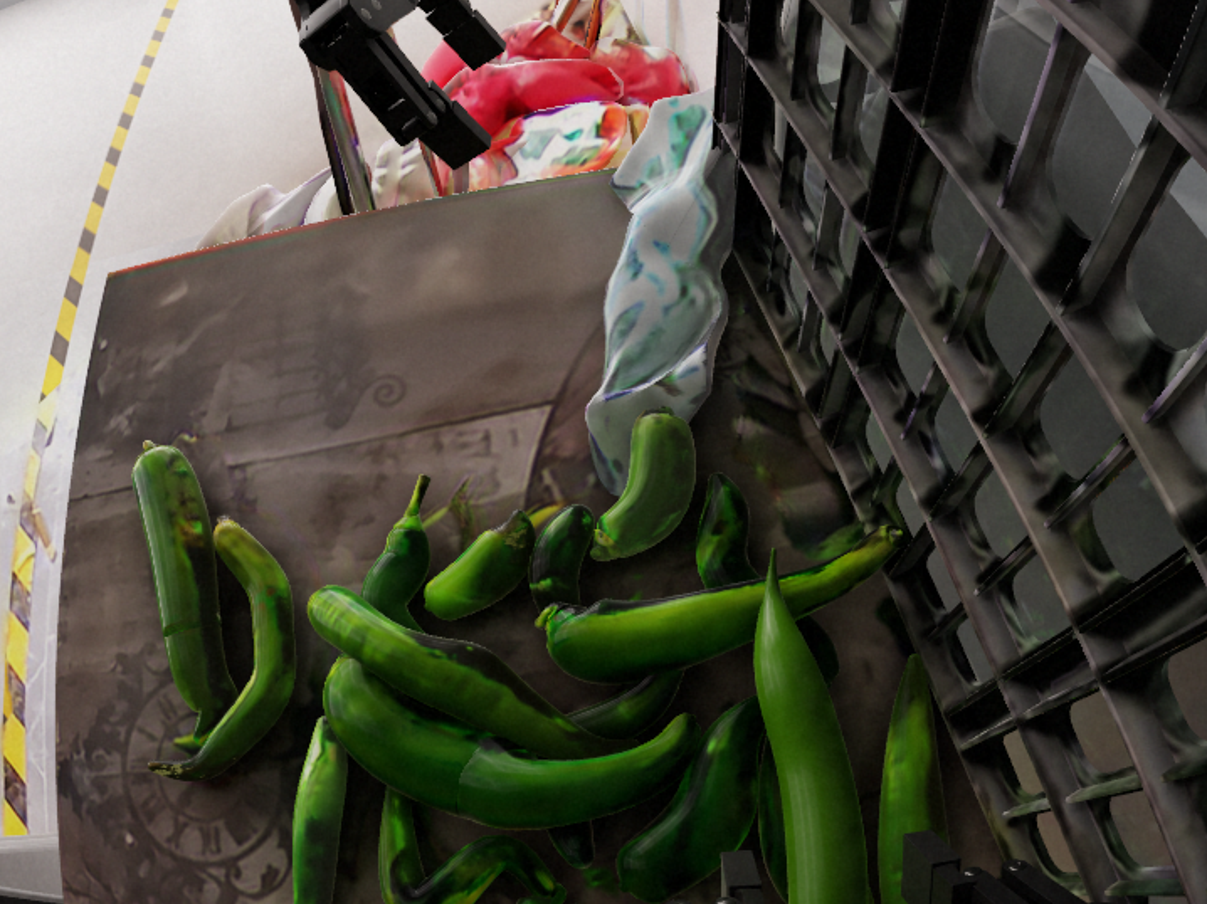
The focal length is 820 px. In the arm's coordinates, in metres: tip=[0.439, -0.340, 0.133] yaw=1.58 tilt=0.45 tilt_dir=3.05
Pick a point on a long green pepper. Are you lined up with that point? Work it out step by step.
Long green pepper: pixel (826, 802)
Spot straight below the gripper: (767, 886)
Error right in the image: about 0.013 m
Error up in the image: about 0.025 m
Image right, in the arm's axes = (cos(yaw), sin(yaw)) = (cos(1.58), sin(1.58)) = (-0.009, 1.000)
Image up, in the arm's axes = (-sin(yaw), cos(yaw)) = (-1.000, -0.009)
Move = error right * image right + error up * image up = 0.013 * (-0.009, 1.000) + 0.025 * (-1.000, -0.009) = (-0.025, 0.013) m
Target = tip + move = (0.439, -0.340) + (-0.025, 0.013) = (0.414, -0.327) m
Length of the move = sqrt((-0.025)^2 + 0.013^2) = 0.028 m
Lined up (within 0.02 m)? 0.028 >= 0.02, so no
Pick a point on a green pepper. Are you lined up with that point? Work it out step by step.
Green pepper: pixel (639, 523)
Spot straight below the gripper: (767, 886)
Error right in the image: about -0.041 m
Error up in the image: about 0.131 m
Image right, in the arm's axes = (cos(yaw), sin(yaw)) = (cos(1.58), sin(1.58)) = (-0.009, 1.000)
Image up, in the arm's axes = (-sin(yaw), cos(yaw)) = (-1.000, -0.009)
Move = error right * image right + error up * image up = -0.041 * (-0.009, 1.000) + 0.131 * (-1.000, -0.009) = (-0.131, -0.042) m
Target = tip + move = (0.439, -0.340) + (-0.131, -0.042) = (0.308, -0.382) m
Length of the move = sqrt((-0.131)^2 + (-0.042)^2) = 0.138 m
Lined up (within 0.02 m)? 0.138 >= 0.02, so no
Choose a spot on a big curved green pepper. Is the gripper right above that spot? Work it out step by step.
Big curved green pepper: pixel (434, 755)
Spot straight below the gripper: (767, 886)
Error right in the image: about -0.109 m
Error up in the image: about 0.043 m
Image right, in the arm's axes = (cos(yaw), sin(yaw)) = (cos(1.58), sin(1.58)) = (-0.009, 1.000)
Image up, in the arm's axes = (-sin(yaw), cos(yaw)) = (-1.000, -0.009)
Move = error right * image right + error up * image up = -0.109 * (-0.009, 1.000) + 0.043 * (-1.000, -0.009) = (-0.042, -0.109) m
Target = tip + move = (0.439, -0.340) + (-0.042, -0.109) = (0.397, -0.449) m
Length of the move = sqrt((-0.042)^2 + (-0.109)^2) = 0.117 m
Lined up (within 0.02 m)? 0.117 >= 0.02, so no
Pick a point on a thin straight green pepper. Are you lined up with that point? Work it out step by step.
Thin straight green pepper: pixel (315, 889)
Spot straight below the gripper: (767, 886)
Error right in the image: about -0.150 m
Error up in the image: about -0.006 m
Image right, in the arm's axes = (cos(yaw), sin(yaw)) = (cos(1.58), sin(1.58)) = (-0.009, 1.000)
Image up, in the arm's axes = (-sin(yaw), cos(yaw)) = (-1.000, -0.009)
Move = error right * image right + error up * image up = -0.150 * (-0.009, 1.000) + (-0.006) * (-1.000, -0.009) = (0.007, -0.150) m
Target = tip + move = (0.439, -0.340) + (0.007, -0.150) = (0.446, -0.490) m
Length of the move = sqrt(0.007^2 + (-0.150)^2) = 0.150 m
Lined up (within 0.02 m)? 0.150 >= 0.02, so no
